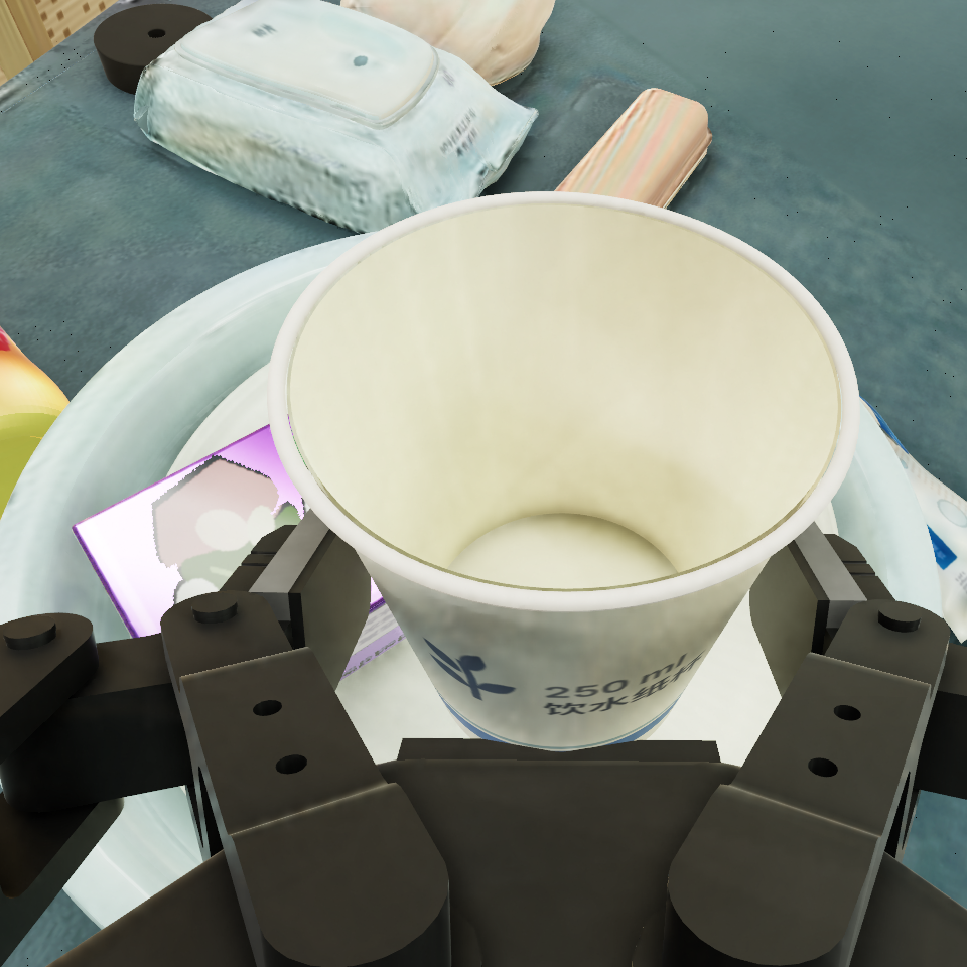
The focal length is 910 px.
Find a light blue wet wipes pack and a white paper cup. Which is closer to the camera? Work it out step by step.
Light blue wet wipes pack: pixel (315, 136), depth ≈ 43.0 cm
White paper cup: pixel (641, 419), depth ≈ 16.9 cm
Depths: 16.9 < 43.0
Closer: white paper cup
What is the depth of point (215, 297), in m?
0.292
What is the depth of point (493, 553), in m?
0.188
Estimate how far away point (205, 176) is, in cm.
47.2
